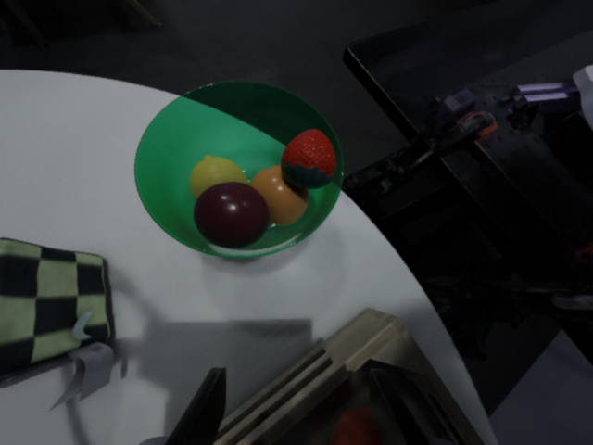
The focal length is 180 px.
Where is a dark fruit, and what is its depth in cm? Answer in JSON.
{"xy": [242, 224], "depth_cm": 11.8}
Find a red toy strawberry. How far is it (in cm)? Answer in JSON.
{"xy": [298, 165], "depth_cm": 13.0}
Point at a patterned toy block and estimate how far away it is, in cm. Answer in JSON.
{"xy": [55, 317], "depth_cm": 12.2}
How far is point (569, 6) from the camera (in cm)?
38.9
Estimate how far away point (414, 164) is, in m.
0.235
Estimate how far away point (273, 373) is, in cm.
16.6
